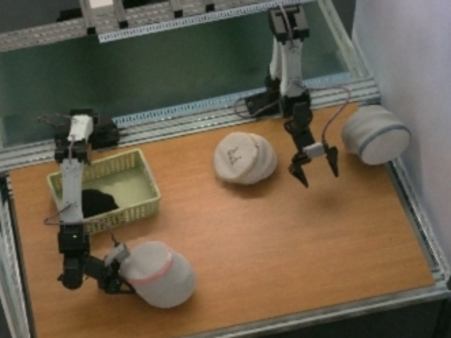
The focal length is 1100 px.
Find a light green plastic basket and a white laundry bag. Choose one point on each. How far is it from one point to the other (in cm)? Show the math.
Light green plastic basket: pixel (139, 188), depth ≈ 331.8 cm
White laundry bag: pixel (230, 157), depth ≈ 327.9 cm
Gap across the image ≈ 28.5 cm
Depth gap = 331.8 − 327.9 = 3.9 cm
Total distance = √(gap across the image² + depth gap²) = √(28.5² + 3.9²) = 28.8 cm
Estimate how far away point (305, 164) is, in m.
3.21
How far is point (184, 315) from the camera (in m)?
3.04
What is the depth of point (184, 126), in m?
3.45
